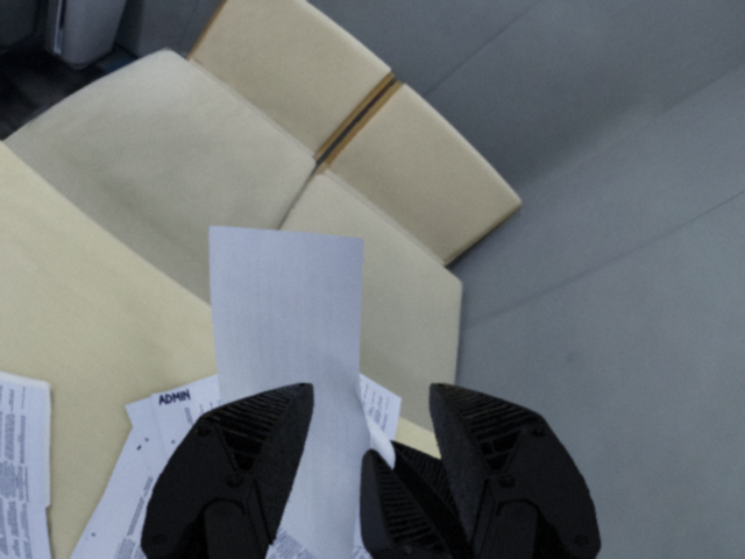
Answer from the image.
I need to know which of the spot at <211, 266> and the spot at <48, 424> is closer to the gripper fingertips. Answer in a sentence.
Answer: Of the spot at <211, 266> and the spot at <48, 424>, the one closer to the gripper's fingertips is the spot at <211, 266>.
to point at the sheet @ <149, 438> how must the gripper move in left right and up down
Answer in a sentence.
Answer: Along its own axes, the gripper should go toward the sheet @ <149, 438> by 25.8cm to the left and 17.3cm down.
In gripper-forward terms, how far away is the sheet @ <149, 438> from the tips? Answer in a sentence.
Answer: The approach-axis offset between the TCP and the sheet @ <149, 438> is 17.0cm.
Depth reading at the spot at <225, 313>? Answer in a sentence.
Answer: The range from the camera to the spot at <225, 313> is 30.6cm.
Determine if the spot at <225, 313> is positioned left of the end effector. (Y/N)
Answer: Y
